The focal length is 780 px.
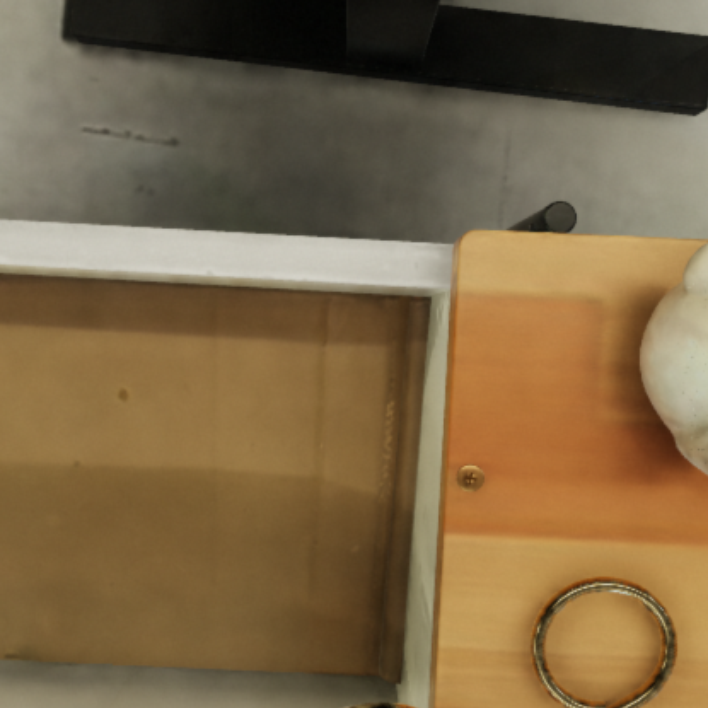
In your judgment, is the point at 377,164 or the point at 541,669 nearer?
the point at 541,669

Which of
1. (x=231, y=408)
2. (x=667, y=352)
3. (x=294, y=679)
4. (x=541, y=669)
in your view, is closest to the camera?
(x=667, y=352)

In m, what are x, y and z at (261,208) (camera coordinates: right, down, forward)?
(-0.091, -0.143, 0.768)

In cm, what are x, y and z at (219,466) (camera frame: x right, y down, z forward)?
(-5.0, 4.2, 28.9)

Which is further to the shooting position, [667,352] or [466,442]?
[466,442]

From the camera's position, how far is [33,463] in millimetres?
288

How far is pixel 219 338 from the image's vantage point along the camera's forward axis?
0.28 metres

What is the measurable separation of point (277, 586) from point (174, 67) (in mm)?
608

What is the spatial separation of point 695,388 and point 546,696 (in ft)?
0.29

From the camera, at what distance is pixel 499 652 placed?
0.649ft

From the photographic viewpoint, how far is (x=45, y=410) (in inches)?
11.17

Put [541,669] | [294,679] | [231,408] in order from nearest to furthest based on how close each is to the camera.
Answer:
1. [541,669]
2. [231,408]
3. [294,679]

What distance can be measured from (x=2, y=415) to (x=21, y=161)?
561mm

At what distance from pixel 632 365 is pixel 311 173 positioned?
2.001ft

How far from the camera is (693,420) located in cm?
17.2

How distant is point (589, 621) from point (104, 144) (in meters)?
0.70

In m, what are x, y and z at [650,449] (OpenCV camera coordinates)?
(0.074, 0.024, 0.196)

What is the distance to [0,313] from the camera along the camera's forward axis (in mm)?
274

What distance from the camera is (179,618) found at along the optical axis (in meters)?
0.30

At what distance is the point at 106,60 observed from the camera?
75.9 cm

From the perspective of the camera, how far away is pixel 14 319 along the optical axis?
0.902 ft

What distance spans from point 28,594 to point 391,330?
17.3cm

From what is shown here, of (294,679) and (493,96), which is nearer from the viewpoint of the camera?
(294,679)
